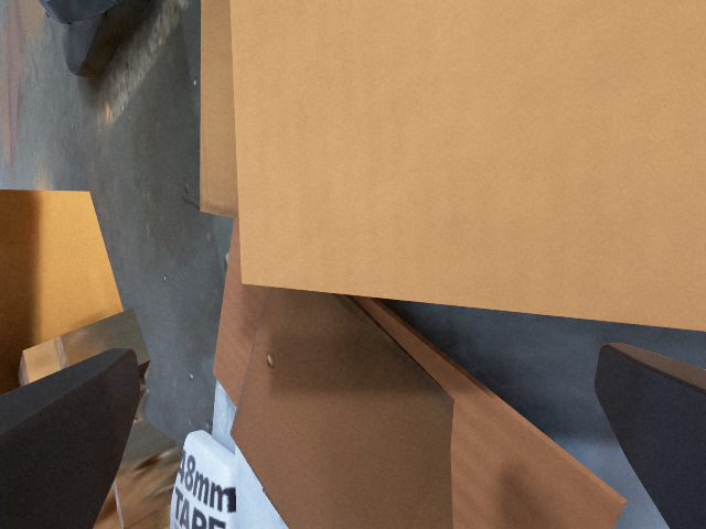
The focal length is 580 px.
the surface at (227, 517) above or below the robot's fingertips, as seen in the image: below
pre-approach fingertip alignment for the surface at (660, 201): right 6.3 cm; up 2.8 cm
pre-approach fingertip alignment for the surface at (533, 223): right 4.2 cm; up 2.0 cm
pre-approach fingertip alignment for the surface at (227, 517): left 7.2 cm; down 21.8 cm
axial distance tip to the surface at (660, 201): 1.9 cm
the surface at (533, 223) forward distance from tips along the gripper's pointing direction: 3.6 cm
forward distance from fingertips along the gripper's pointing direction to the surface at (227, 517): 21.4 cm
